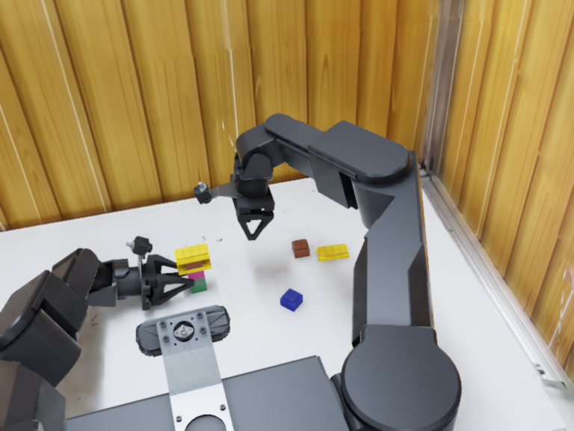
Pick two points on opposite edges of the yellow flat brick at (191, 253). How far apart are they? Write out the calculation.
True size ≈ 6.3 cm
Opposite edges: (175, 257), (208, 250)
Size in pixels = √((208 − 175)² + (257 − 250)²) = 34 px
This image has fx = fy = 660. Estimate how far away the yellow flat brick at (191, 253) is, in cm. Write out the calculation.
Distance from the camera = focal length × true size / size in pixels = 660 × 6.3 / 34 = 122.3 cm
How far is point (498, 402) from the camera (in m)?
1.095
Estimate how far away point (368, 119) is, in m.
1.505
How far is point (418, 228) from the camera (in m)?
0.831
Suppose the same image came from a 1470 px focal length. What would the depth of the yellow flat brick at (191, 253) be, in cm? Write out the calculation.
Distance from the camera = focal length × true size / size in pixels = 1470 × 6.3 / 34 = 272.4 cm
